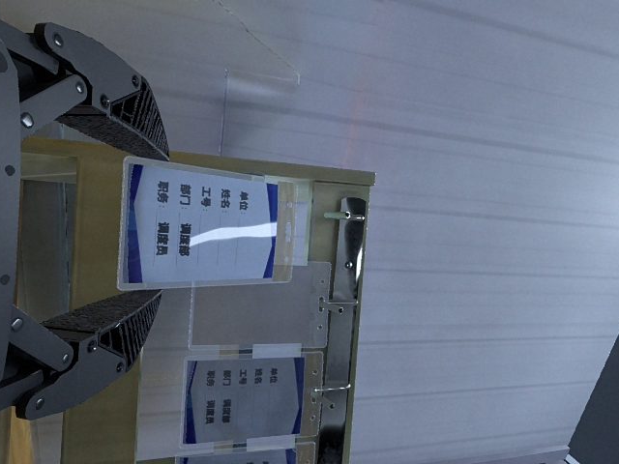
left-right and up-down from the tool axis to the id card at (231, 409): right: 0.03 m, then down: 0.15 m
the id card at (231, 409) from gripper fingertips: 0.16 m
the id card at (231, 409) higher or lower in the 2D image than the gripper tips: lower
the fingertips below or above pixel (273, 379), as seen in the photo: above
